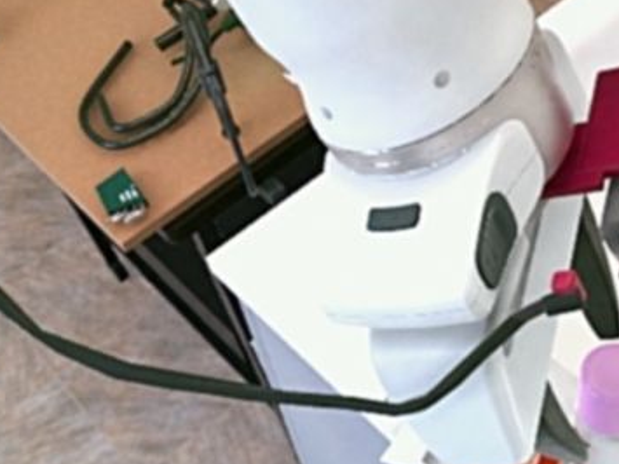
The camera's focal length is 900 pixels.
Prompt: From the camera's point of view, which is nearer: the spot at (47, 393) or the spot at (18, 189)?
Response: the spot at (47, 393)

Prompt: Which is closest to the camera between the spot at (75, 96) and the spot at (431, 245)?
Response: the spot at (431, 245)

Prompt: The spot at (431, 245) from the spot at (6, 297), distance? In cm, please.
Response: 16.6 cm

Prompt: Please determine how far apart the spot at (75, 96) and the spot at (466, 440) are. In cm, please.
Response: 74.2 cm

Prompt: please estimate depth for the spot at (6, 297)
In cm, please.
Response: 35.0 cm

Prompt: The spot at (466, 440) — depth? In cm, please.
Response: 33.0 cm

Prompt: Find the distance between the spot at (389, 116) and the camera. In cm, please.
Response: 29.8 cm

